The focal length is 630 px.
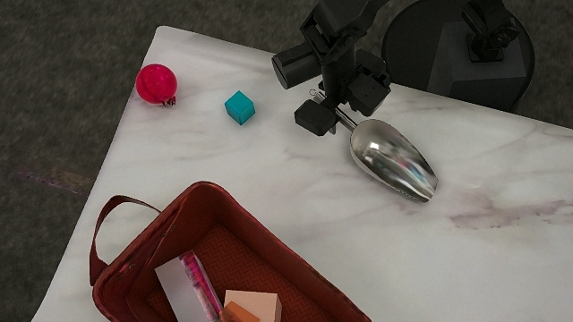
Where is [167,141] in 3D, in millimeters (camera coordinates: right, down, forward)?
(-228, -37, 1203)

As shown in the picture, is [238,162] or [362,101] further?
[238,162]

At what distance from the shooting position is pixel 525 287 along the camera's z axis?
40.93 inches

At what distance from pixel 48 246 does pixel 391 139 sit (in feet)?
4.008

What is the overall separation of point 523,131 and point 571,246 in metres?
0.228

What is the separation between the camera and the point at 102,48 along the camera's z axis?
2.197 metres

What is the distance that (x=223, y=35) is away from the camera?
218.3cm

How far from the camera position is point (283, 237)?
1.106m

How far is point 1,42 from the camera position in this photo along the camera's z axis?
7.351 ft

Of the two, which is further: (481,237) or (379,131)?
(379,131)

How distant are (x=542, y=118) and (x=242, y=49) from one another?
112.0cm

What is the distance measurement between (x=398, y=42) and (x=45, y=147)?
1.181m

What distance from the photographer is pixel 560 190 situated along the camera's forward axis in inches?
43.51

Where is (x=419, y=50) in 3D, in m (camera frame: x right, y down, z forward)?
(0.392, -0.326, 1.846)

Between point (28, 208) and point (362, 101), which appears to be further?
point (28, 208)

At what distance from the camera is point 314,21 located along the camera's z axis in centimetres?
96.2

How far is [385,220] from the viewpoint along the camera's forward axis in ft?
3.628

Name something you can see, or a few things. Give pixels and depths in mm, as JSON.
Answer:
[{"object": "stainless steel scoop", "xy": [395, 162], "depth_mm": 1147}, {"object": "white pink box", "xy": [186, 301], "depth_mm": 989}, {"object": "teal cube", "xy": [236, 102], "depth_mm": 1180}, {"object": "red pomegranate", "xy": [158, 76], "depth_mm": 1178}]
